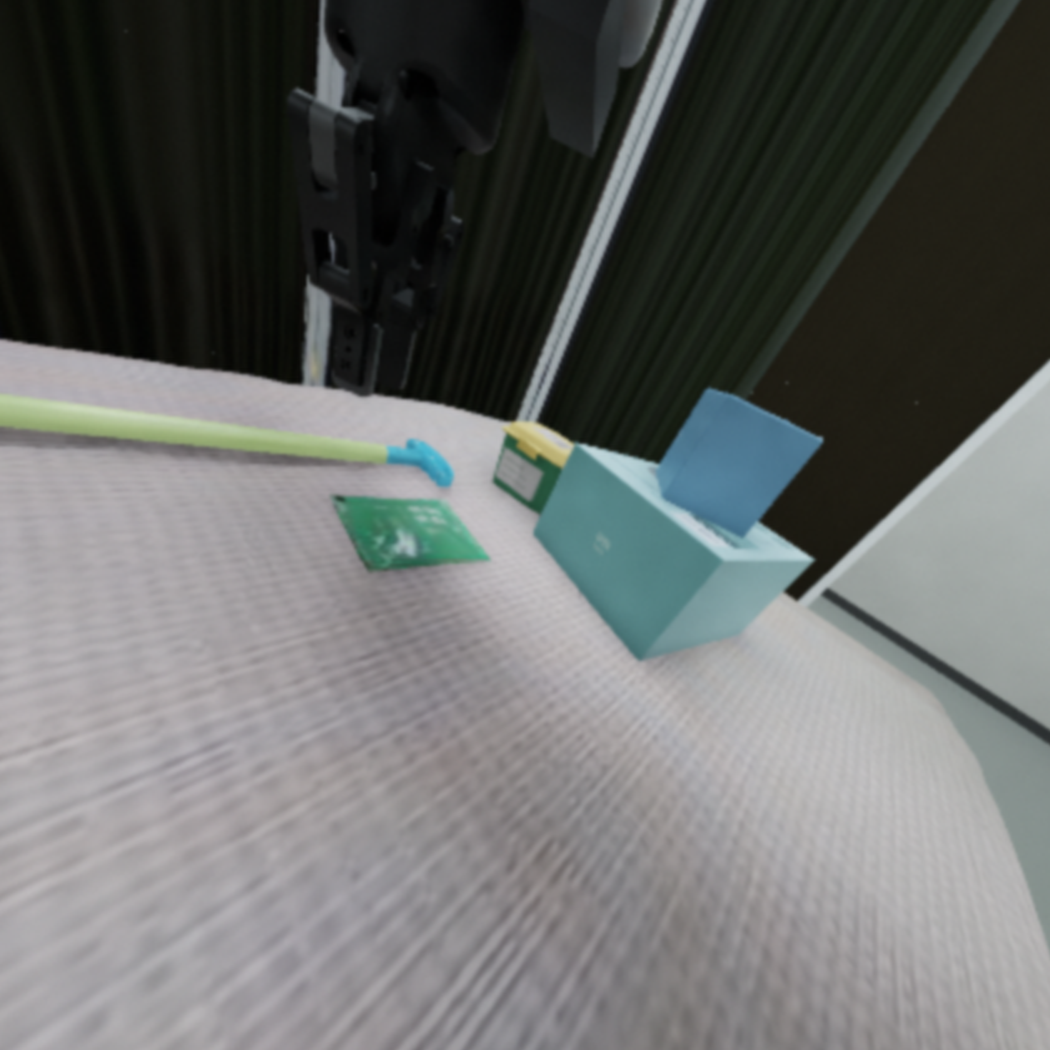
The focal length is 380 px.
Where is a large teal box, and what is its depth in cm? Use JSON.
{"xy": [667, 564], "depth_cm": 25.6}
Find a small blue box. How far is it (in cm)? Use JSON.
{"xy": [734, 450], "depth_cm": 25.9}
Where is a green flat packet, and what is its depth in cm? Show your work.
Position in the image: (400, 542)
Edges: (346, 533), (476, 539)
Size in pixels = √((476 - 346)² + (539 - 533)²) = 130 px
Actual size ≈ 9.9 cm
Distance = focal length · actual size / size in pixels = 380 · 9.9 / 130 = 28.9 cm
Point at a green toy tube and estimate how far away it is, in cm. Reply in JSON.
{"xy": [68, 420], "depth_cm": 22.1}
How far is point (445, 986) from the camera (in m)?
0.11
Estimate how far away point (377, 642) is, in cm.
20.2
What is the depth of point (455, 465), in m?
0.44
